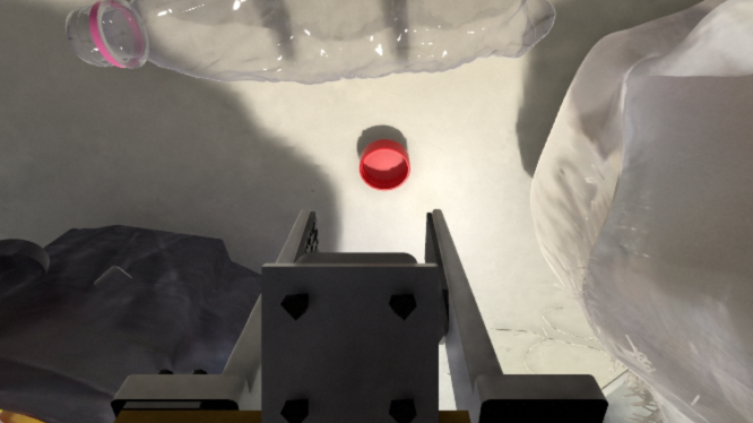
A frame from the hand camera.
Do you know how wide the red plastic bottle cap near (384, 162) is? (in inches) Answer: 1.2 in
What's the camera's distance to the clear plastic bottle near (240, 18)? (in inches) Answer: 6.0 in
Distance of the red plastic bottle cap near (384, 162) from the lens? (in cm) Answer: 24.3 cm
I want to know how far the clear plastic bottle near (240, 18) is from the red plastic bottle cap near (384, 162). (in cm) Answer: 12.0 cm
